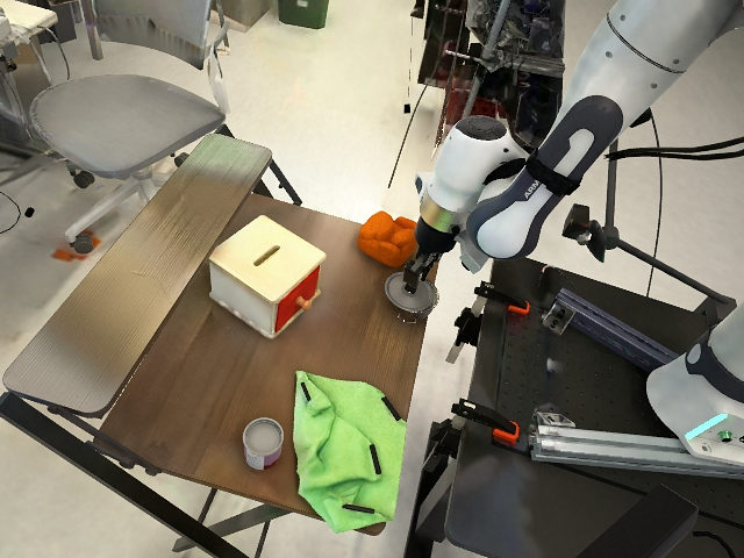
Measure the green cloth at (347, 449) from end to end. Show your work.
Real size ≈ 24.0 cm
Opposite edges: (343, 532), (352, 381)
Size in the image = √((352 - 343)² + (532 - 381)²) = 151 px
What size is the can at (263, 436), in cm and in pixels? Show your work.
Real size ≈ 7.6 cm
Opposite edges: (263, 417), (263, 469)
Size in the image = 469 - 417 = 52 px
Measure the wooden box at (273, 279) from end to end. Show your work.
Real size ≈ 19.0 cm
Opposite edges: (222, 243), (311, 306)
Size in the image = √((311 - 222)² + (306 - 243)²) = 109 px
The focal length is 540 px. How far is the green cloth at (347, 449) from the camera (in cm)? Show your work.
Distance from the camera = focal length · real size / size in the image = 540 · 24.0 / 151 = 85.8 cm
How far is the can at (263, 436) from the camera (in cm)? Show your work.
Distance from the camera = focal length · real size / size in the image = 540 · 7.6 / 52 = 78.9 cm
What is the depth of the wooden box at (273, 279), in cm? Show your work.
Distance from the camera = focal length · real size / size in the image = 540 · 19.0 / 109 = 94.1 cm
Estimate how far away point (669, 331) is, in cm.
105.2
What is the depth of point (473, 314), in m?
1.05
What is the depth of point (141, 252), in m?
0.88
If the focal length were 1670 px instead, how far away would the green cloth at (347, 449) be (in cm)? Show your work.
Distance from the camera = focal length · real size / size in the image = 1670 · 24.0 / 151 = 265.4 cm
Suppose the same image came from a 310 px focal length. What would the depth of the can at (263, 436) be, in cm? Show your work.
Distance from the camera = focal length · real size / size in the image = 310 · 7.6 / 52 = 45.3 cm
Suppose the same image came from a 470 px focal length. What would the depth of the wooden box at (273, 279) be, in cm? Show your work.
Distance from the camera = focal length · real size / size in the image = 470 · 19.0 / 109 = 81.9 cm
